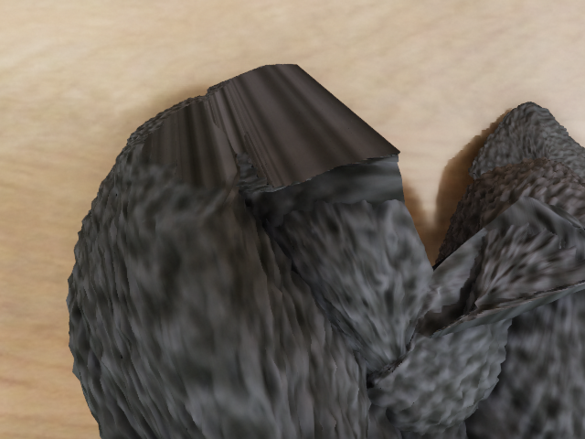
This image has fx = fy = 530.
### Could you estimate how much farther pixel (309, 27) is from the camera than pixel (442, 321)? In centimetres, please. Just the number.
7.5

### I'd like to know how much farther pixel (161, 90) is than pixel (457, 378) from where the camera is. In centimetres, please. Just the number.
7.3

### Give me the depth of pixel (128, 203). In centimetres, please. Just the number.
7.9

